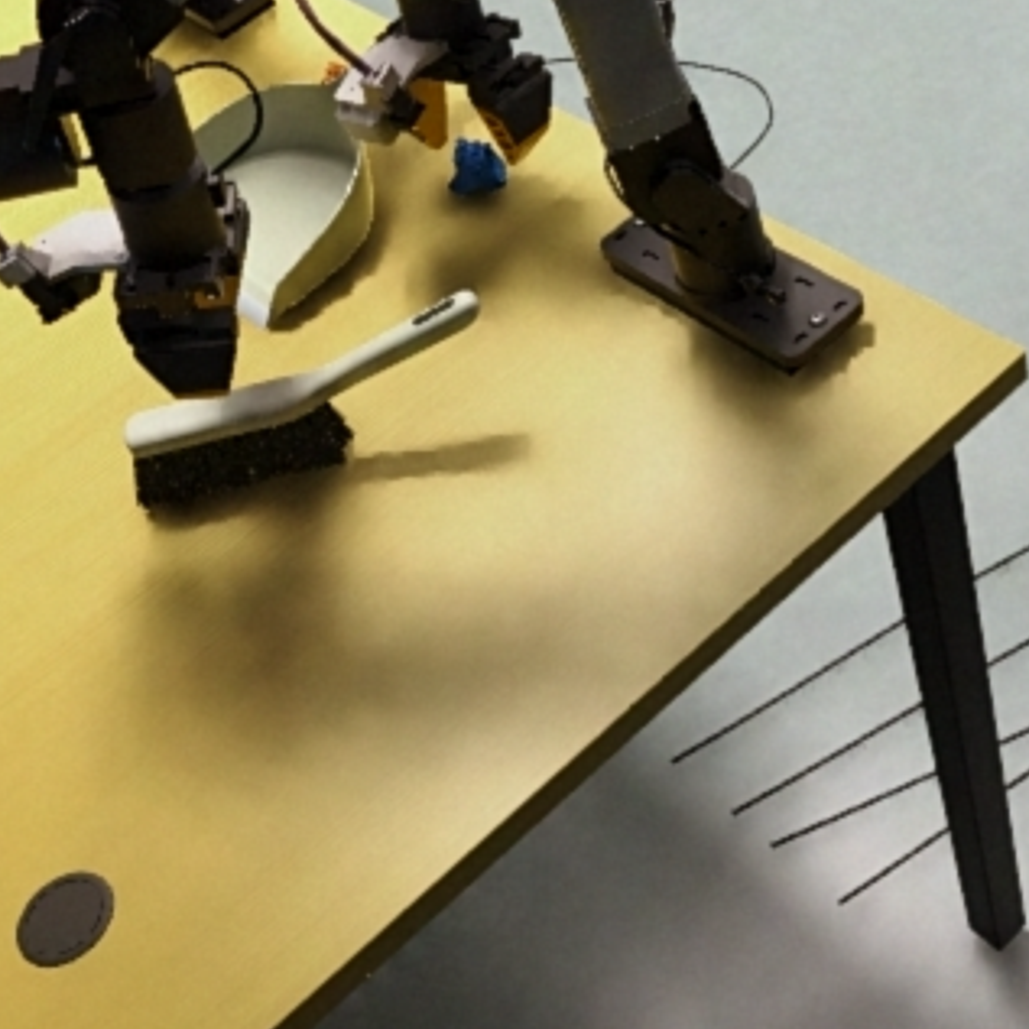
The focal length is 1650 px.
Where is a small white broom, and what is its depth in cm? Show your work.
Position in the image: (196, 446)
Opposite edges: (297, 373), (331, 463)
Size in the image = sqrt((331 - 297)**2 + (463 - 373)**2) = 96 px
True size ~ 6.6 cm
Depth = focal length * true size / size in the image = 1650 * 6.6 / 96 = 113.4 cm
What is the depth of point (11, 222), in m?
1.386
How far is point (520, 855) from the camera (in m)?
1.761
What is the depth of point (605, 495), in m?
1.029
